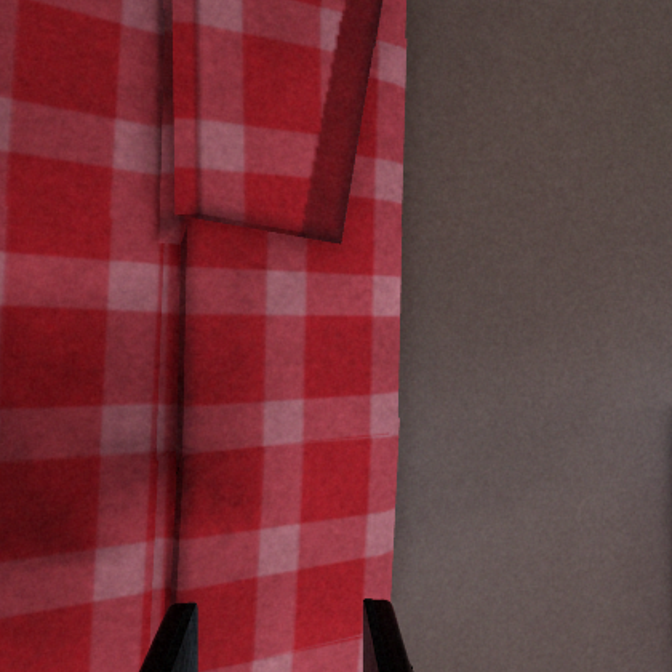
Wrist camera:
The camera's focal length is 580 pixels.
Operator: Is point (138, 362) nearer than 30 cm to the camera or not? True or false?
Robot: true
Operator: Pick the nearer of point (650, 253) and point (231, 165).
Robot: point (231, 165)
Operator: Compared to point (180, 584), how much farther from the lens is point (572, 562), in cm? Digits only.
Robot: 10.2
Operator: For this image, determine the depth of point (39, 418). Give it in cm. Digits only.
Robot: 15.2
